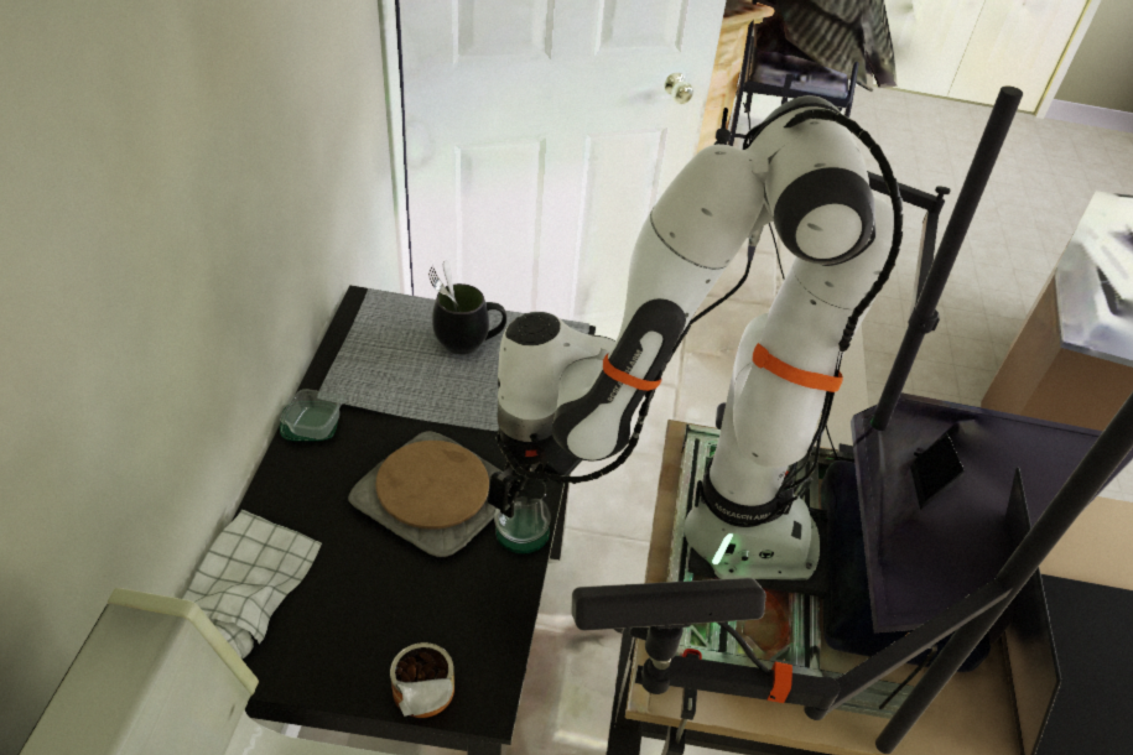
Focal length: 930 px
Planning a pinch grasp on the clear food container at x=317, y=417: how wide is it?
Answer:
around 0.09 m
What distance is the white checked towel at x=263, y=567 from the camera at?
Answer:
around 1.41 m
